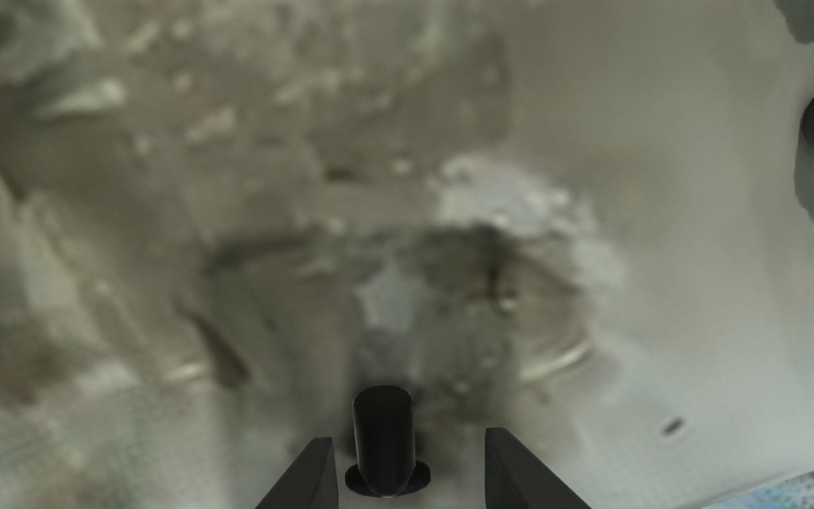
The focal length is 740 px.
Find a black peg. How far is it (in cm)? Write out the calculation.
Position in the image: (384, 448)
Endpoints: (385, 497), (397, 387)
Size in the image = √((397 - 385)² + (497 - 387)²) = 111 px
True size ≈ 1.7 cm
Depth = focal length · true size / size in the image = 740 · 1.7 / 111 = 11.3 cm
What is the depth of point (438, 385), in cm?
11.7
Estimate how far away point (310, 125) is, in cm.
10.2
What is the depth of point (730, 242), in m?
0.110
